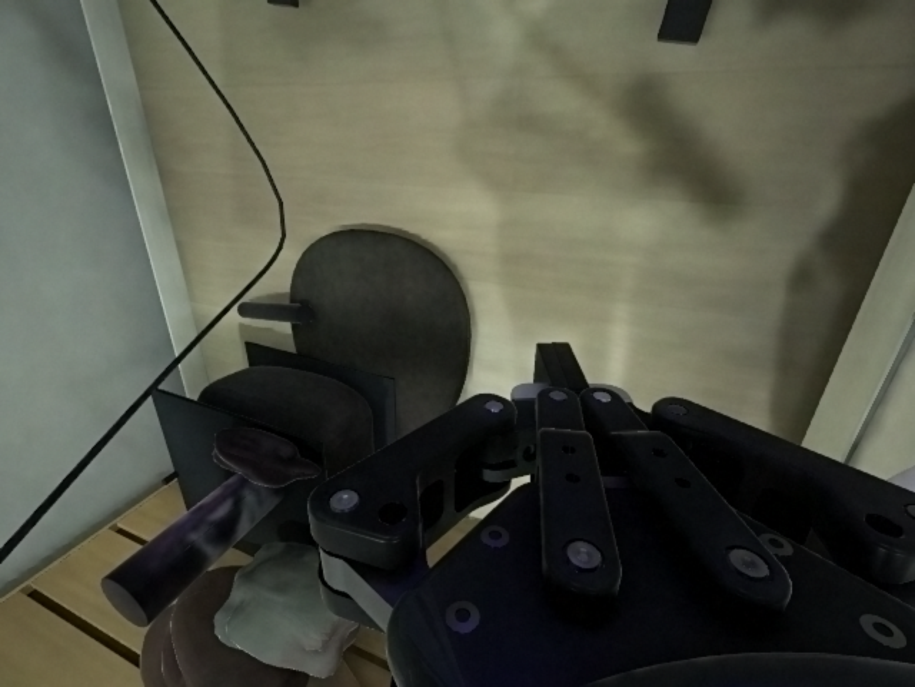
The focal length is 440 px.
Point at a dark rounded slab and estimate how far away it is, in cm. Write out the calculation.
Pixel: (408, 315)
Opposite edges: (304, 251), (463, 385)
Span in pixels = sqrt((463 - 304)^2 + (385 - 251)^2) = 208 px
True span ≈ 58.0 cm
Depth = focal length * true span / span in pixels = 440 * 58.0 / 208 = 122.7 cm
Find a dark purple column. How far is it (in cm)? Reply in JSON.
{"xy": [145, 600], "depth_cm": 80.5}
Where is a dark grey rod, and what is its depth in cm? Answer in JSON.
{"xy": [279, 311], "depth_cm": 129.3}
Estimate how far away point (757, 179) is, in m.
0.850
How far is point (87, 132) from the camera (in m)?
1.263
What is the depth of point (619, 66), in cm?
86.5
